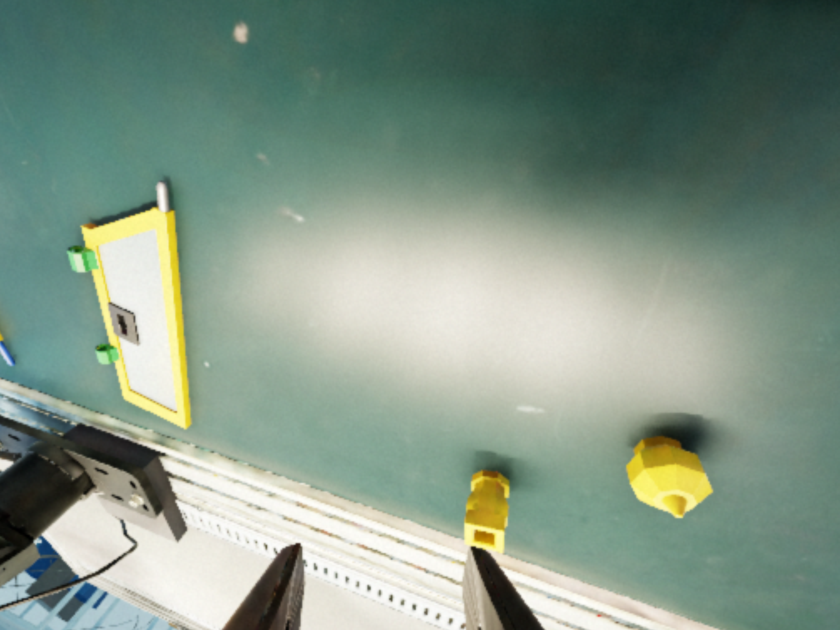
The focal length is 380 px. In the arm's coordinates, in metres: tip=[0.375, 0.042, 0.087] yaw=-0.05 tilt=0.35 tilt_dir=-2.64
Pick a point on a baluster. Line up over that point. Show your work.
Baluster: pixel (491, 517)
Spot straight below the gripper: (456, 342)
Gap right in the image ≈ 0.034 m
Gap up in the image ≈ -0.078 m
Image right, in the arm's axes = (cos(yaw), sin(yaw)) = (cos(-0.05), sin(-0.05)) = (0.999, -0.050)
Image up, in the arm's axes = (-sin(yaw), cos(yaw)) = (0.050, 0.999)
Move = gap right × image right + gap up × image up = 0.034 × (0.999, -0.050) + (-0.078) × (0.050, 0.999) = (0.030, -0.080) m
New position = tip + move = (0.375, 0.042) + (0.030, -0.080) = (0.405, -0.038) m
Distance to move = √(0.030² + (-0.080)²) = 0.085 m
Already lined up (within 0.02 m)? 0.085 ≥ 0.02, so no
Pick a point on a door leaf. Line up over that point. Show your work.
Door leaf: pixel (142, 325)
Spot straight below the gripper: (456, 342)
Gap right in the image ≈ -0.191 m
Gap up in the image ≈ -0.026 m (measured in the arm's xy plane; from this camera angle, the point appears above the landing spot)
Image right, in the arm's axes = (cos(yaw), sin(yaw)) = (cos(-0.05), sin(-0.05)) = (0.999, -0.050)
Image up, in the arm's axes = (-sin(yaw), cos(yaw)) = (0.050, 0.999)
Move = gap right × image right + gap up × image up = -0.191 × (0.999, -0.050) + (-0.026) × (0.050, 0.999) = (-0.192, -0.016) m
New position = tip + move = (0.375, 0.042) + (-0.192, -0.016) = (0.183, 0.026) m
Distance to move = √((-0.192)² + (-0.016)²) = 0.193 m
Already lined up (within 0.02 m)? 0.193 ≥ 0.02, so no
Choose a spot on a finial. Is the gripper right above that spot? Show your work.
Finial: pixel (655, 473)
Spot straight below the gripper: (456, 342)
Gap right in the image ≈ 0.088 m
Gap up in the image ≈ -0.029 m
Image right, in the arm's axes = (cos(yaw), sin(yaw)) = (cos(-0.05), sin(-0.05)) = (0.999, -0.050)
Image up, in the arm's axes = (-sin(yaw), cos(yaw)) = (0.050, 0.999)
Move = gap right × image right + gap up × image up = 0.088 × (0.999, -0.050) + (-0.029) × (0.050, 0.999) = (0.086, -0.033) m
New position = tip + move = (0.375, 0.042) + (0.086, -0.033) = (0.461, 0.009) m
Distance to move = √(0.086² + (-0.033)²) = 0.092 m
Lined up (within 0.02 m)? 0.092 ≥ 0.02, so no
